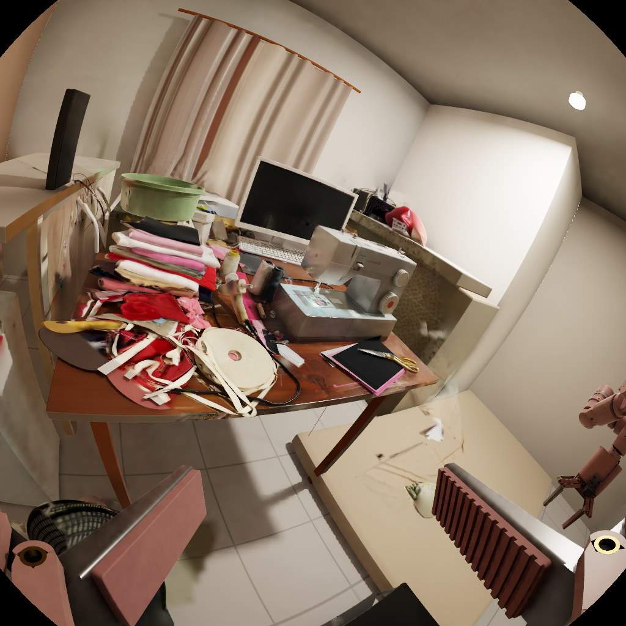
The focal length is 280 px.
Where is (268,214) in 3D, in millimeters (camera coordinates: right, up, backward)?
(-195, 433, -1160)

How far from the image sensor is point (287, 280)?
3.499 ft

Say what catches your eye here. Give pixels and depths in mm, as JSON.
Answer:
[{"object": "sewing machine", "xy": [358, 260], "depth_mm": 727}, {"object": "computer monitor", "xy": [293, 209], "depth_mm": 1191}, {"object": "pinkish-grey thread cone", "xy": [257, 282], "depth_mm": 846}, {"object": "cream tape roll", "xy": [242, 378], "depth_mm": 522}]

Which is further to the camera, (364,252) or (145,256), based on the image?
(364,252)

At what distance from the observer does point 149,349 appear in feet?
1.49

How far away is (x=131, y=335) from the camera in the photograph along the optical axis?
1.473ft

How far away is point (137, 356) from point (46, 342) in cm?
20.0

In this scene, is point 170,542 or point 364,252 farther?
point 364,252

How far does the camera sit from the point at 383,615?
51.2 cm

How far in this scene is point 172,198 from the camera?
2.248ft

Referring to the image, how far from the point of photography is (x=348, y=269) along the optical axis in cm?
72.8

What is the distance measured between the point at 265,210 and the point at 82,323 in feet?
2.97

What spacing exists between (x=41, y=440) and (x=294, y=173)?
1.50 m

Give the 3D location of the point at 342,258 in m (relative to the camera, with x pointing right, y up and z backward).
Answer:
(0.074, 0.137, -0.696)

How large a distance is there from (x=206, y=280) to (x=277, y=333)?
0.23m

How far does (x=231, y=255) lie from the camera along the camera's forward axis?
86.0 centimetres

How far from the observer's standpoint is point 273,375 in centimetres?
57.5

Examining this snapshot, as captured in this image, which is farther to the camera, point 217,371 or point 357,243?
point 357,243
